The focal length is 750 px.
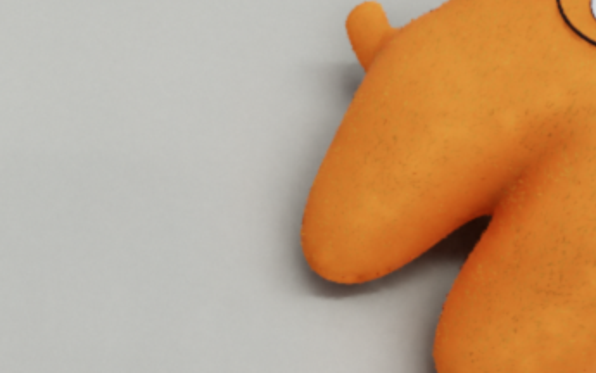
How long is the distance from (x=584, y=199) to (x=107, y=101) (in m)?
0.118

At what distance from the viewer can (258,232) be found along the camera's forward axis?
0.603 ft

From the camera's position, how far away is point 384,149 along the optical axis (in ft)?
0.531

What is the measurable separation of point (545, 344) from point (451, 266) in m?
0.039

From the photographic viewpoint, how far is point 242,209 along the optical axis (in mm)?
186

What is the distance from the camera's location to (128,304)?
17.0cm

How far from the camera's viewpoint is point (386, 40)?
187mm

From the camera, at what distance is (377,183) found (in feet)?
0.530

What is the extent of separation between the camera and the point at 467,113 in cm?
16.0

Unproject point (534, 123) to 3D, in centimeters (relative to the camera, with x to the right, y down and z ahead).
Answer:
(4.7, -1.2, 15.9)

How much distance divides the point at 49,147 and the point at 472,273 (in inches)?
4.26

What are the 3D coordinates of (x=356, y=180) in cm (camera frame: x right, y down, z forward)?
(1.2, -0.1, 16.3)

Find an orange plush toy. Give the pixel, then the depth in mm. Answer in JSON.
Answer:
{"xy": [579, 82], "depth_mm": 158}

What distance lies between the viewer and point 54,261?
173mm
